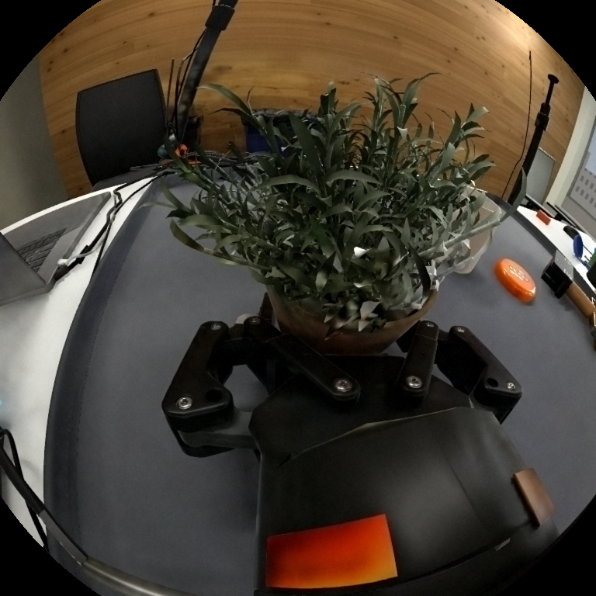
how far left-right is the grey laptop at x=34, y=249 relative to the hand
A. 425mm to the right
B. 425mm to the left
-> B.
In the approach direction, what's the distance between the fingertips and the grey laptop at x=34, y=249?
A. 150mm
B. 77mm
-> B.
